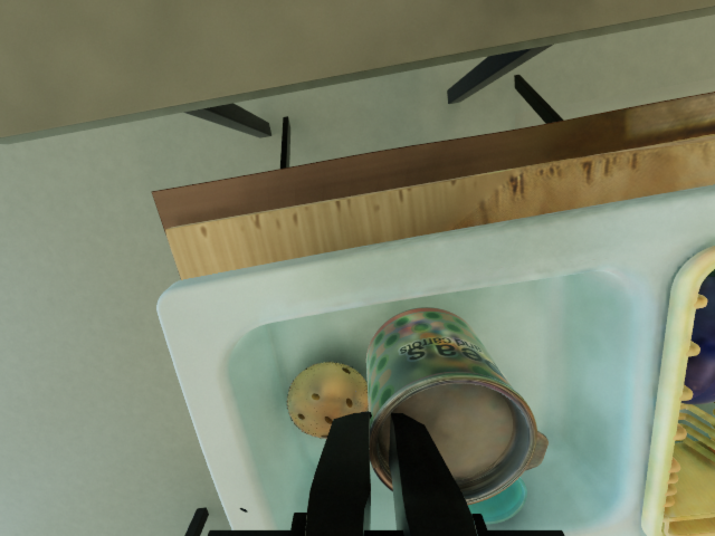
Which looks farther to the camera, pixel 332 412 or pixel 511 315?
pixel 511 315

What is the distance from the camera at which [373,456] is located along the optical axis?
128 millimetres

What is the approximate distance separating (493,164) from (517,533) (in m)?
0.20

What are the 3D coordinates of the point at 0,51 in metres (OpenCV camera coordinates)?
(-0.227, -0.137, 0.211)

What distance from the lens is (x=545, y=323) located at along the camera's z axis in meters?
0.22

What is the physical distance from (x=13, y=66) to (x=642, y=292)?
0.39 metres

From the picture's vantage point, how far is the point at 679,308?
150mm

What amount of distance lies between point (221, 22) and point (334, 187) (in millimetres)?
122

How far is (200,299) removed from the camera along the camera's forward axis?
0.499 ft

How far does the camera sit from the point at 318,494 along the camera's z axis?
0.09 meters

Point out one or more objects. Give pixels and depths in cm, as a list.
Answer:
- can (404, 342): 14.8 cm
- yellow dish rack (683, 478): 20.3 cm

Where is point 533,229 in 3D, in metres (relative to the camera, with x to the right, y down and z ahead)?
(0.077, -0.017, 0.145)

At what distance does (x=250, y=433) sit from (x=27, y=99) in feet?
0.85

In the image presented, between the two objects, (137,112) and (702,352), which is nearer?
(702,352)

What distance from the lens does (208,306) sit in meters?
0.15

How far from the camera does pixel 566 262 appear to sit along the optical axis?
15.0cm

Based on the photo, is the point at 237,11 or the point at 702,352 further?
the point at 237,11

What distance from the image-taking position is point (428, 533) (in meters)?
0.09
